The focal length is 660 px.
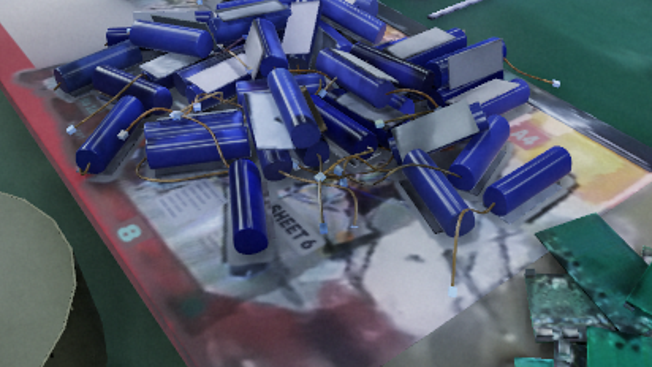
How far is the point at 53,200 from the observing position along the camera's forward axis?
1584mm

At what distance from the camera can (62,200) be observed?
62.30 inches

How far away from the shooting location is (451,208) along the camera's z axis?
36.4cm

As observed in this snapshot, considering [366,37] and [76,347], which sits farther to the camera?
[76,347]

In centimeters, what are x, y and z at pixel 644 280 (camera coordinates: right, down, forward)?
(16.2, 5.0, 32.0)

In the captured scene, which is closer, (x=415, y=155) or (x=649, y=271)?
(x=649, y=271)

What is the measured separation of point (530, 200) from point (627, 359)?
5.10 inches

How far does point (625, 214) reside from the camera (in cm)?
38.3

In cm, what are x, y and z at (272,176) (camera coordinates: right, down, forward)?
(-3.3, -0.5, 41.6)

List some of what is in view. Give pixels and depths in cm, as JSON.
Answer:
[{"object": "blue cylinder", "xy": [483, 160], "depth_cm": 40.2}]

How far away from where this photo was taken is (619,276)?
0.328 m

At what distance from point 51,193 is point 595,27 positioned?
1.362 metres

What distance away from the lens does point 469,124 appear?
40.2 centimetres

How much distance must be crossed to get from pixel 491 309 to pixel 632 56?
1.039 feet

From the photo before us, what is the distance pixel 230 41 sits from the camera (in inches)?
21.39

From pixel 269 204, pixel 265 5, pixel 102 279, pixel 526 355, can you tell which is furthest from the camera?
pixel 102 279

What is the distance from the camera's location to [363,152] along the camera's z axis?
16.56 inches

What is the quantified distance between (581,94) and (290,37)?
0.758 ft
